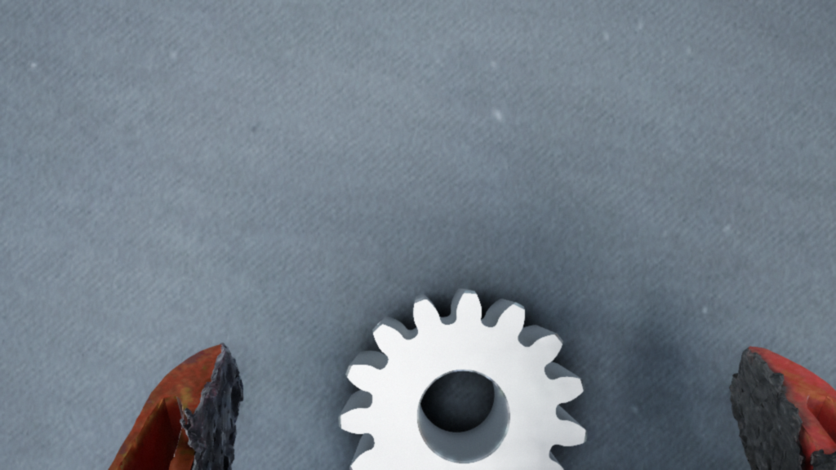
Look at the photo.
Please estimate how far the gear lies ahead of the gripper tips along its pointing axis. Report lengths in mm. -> 10
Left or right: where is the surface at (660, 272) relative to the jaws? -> right
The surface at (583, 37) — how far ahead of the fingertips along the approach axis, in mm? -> 80
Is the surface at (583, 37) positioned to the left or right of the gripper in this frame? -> right
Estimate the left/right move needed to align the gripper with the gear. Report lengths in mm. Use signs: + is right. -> 7
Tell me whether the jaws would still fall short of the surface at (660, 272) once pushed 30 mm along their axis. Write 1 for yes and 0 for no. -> 1
